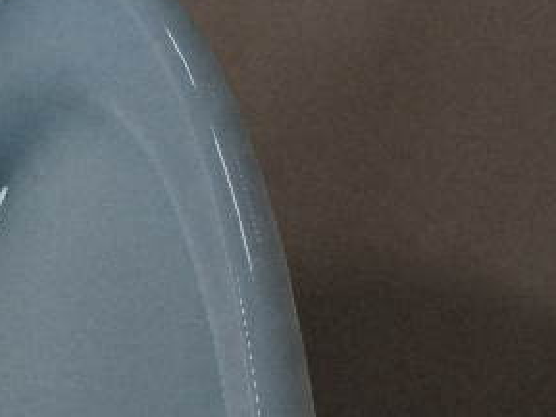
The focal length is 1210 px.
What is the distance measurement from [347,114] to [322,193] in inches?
0.47

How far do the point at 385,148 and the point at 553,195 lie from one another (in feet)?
0.105

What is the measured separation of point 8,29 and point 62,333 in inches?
1.93

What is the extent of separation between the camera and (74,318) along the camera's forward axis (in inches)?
6.08

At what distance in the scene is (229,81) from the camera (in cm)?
20.6

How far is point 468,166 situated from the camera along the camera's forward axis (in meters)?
0.154

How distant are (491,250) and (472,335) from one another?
0.010 meters

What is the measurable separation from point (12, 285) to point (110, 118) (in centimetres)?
4.4

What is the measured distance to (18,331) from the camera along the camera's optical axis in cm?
17.5

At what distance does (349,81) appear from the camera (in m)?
0.178

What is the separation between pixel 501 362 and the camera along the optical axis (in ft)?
0.465

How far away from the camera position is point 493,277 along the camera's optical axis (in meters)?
0.146

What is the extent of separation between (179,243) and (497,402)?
1.65 inches

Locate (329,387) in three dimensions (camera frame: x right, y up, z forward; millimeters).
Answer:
(7, -24, 165)

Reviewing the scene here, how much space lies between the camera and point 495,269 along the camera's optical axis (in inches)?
5.74

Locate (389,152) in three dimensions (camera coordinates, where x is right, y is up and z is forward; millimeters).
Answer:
(15, 8, 167)

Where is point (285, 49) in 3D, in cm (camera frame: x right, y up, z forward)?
(0.1, 2.6, 19.4)

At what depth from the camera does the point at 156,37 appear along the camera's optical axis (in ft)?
0.368
